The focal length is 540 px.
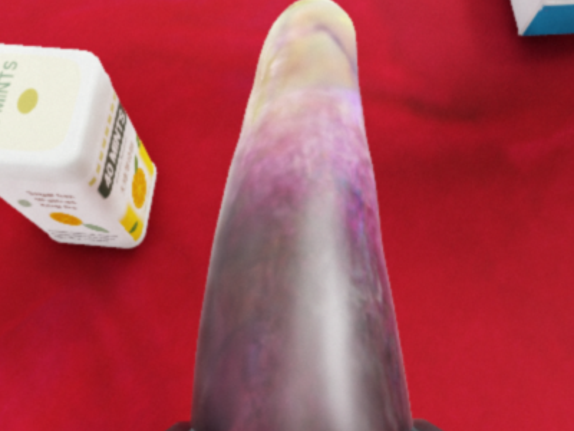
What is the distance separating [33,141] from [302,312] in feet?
0.353

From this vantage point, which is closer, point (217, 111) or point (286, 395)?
point (286, 395)

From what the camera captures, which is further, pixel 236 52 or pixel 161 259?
pixel 236 52

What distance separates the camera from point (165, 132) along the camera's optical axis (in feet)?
0.824

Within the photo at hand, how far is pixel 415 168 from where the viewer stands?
24.5 cm

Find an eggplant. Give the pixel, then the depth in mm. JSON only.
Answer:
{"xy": [314, 417], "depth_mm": 89}

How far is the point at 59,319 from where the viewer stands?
22.0 cm

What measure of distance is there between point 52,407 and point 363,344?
0.532ft

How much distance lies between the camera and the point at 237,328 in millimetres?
99

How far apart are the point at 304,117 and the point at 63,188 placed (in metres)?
0.094

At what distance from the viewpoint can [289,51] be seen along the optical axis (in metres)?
0.135

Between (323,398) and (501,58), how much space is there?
0.752 feet

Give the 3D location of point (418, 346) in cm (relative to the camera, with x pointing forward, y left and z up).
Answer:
(21.7, -5.3, -5.3)

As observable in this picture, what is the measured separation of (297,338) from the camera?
0.094 metres

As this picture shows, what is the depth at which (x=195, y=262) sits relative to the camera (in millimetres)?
229

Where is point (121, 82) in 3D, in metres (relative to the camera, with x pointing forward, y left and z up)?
(0.261, 0.080, 0.064)

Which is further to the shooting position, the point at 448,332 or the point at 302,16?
the point at 448,332

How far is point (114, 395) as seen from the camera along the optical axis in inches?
8.25
